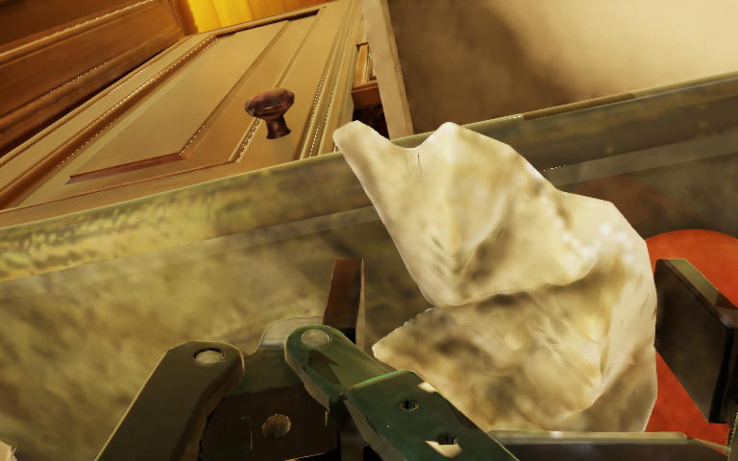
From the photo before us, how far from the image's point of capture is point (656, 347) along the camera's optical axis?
0.509ft

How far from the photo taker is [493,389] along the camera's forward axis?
16.5cm

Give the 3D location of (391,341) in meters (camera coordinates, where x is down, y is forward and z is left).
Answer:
(0.029, 0.170, -0.006)

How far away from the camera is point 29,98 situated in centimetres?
57.3

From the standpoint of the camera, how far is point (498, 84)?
1.337 ft

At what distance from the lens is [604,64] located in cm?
40.1

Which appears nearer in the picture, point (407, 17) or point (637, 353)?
point (637, 353)

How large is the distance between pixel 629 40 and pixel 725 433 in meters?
0.278

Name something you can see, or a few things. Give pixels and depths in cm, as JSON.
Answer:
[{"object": "crumpled tissue", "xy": [539, 251], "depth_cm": 12.7}]

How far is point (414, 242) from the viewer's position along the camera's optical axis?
0.437ft

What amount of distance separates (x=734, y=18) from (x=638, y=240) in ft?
1.049

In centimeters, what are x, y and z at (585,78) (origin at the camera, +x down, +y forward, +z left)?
(-9.3, 40.5, -13.3)

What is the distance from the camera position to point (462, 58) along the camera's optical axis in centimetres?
40.1

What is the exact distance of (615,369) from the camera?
154 millimetres

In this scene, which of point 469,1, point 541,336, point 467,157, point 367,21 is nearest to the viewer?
point 467,157

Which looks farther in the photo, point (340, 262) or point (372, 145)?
point (340, 262)

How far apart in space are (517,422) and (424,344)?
0.032m

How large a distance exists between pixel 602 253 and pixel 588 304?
0.41 inches
